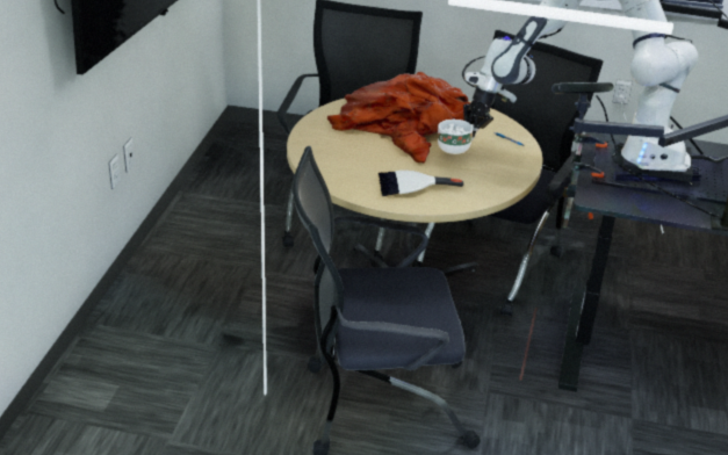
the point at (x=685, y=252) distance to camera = 4.3m
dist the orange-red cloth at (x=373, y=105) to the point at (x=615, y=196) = 1.0m
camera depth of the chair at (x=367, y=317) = 3.2m
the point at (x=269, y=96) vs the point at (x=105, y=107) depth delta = 1.4m
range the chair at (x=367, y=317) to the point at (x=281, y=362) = 0.6m
